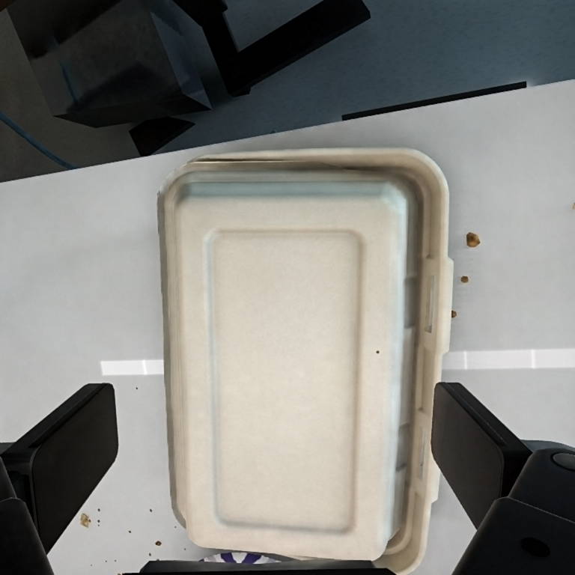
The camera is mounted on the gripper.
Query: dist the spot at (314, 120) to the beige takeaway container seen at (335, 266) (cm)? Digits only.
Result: 98.4
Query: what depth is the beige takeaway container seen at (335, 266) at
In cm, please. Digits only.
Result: 20.4
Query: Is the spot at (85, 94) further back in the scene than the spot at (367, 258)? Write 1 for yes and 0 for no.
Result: 1
